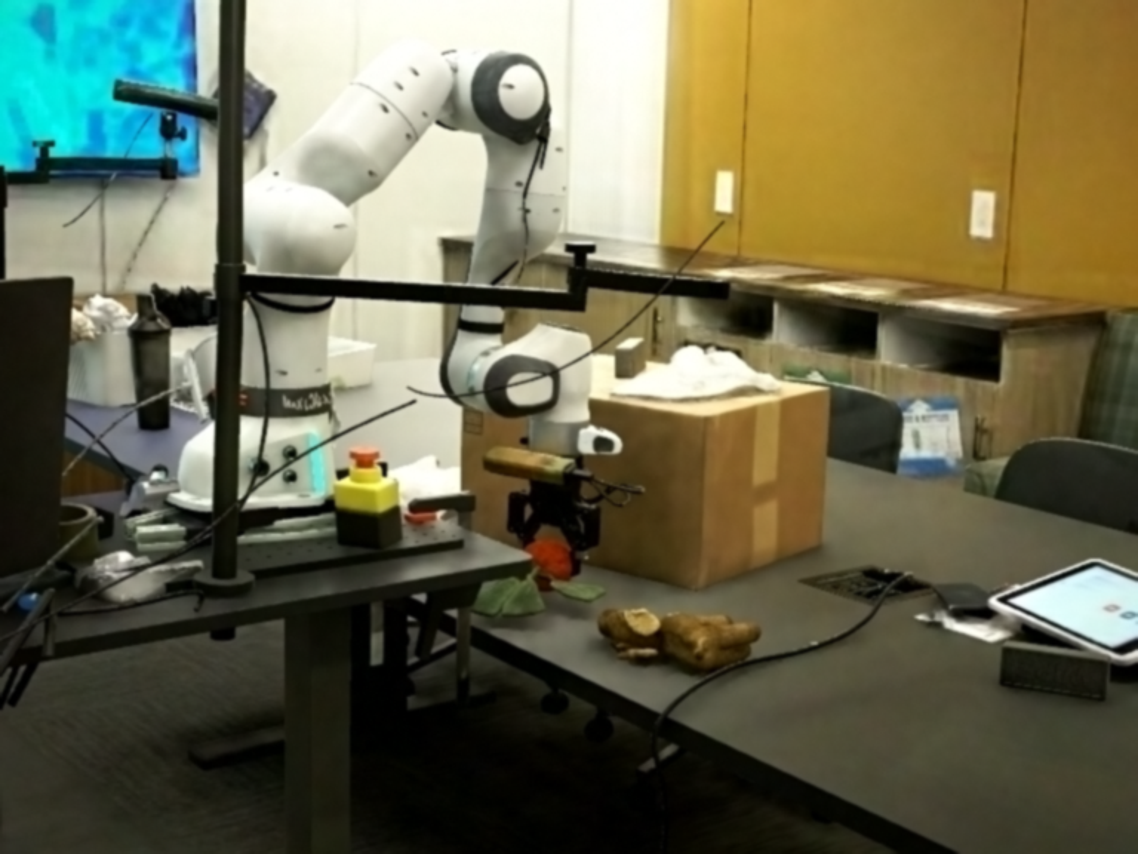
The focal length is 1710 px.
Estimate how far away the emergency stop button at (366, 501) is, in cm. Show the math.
Physical size ~ 12.2 cm
Edges: (363, 448), (370, 548)
Size in the image = sqrt((370 - 363)**2 + (548 - 448)**2) = 100 px
Distance = focal length * physical size / size in the image = 1710 * 12.2 / 100 = 208.6 cm
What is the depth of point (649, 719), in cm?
201.1
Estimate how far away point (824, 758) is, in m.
1.870
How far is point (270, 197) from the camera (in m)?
2.059
